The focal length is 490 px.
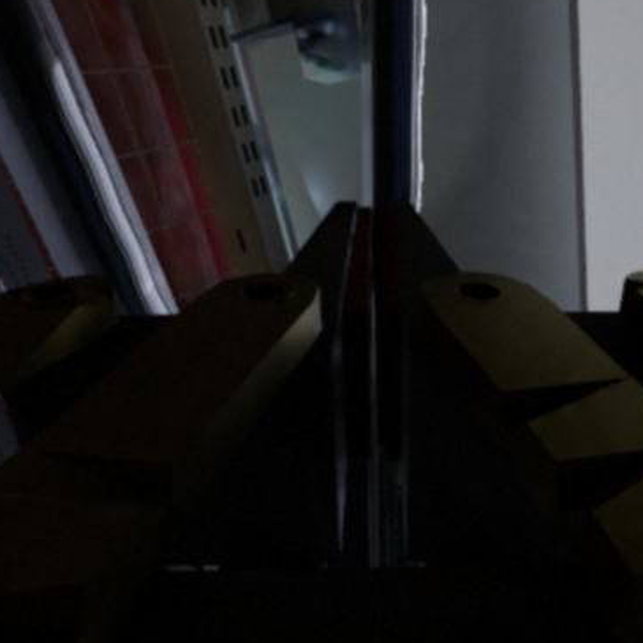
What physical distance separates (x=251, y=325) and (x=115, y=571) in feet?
0.07

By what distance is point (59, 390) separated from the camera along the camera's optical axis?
0.05 metres

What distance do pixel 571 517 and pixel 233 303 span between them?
3.1cm

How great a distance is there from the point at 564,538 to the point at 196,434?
0.04m

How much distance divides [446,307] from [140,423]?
0.081 feet

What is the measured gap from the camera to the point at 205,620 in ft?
0.08

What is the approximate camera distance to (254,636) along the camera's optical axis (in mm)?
23

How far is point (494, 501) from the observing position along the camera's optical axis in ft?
0.15

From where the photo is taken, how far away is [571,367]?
31 mm

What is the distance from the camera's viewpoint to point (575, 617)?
0.073 ft

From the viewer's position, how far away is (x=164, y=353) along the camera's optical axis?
37 mm

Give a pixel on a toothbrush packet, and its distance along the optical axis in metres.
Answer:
[41,157], 0.142 metres

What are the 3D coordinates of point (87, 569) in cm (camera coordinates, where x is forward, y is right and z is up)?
(2.1, -0.9, -0.9)

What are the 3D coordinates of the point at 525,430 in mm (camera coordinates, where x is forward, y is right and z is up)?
(27, 12, -6)

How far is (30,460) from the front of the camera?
2.8cm
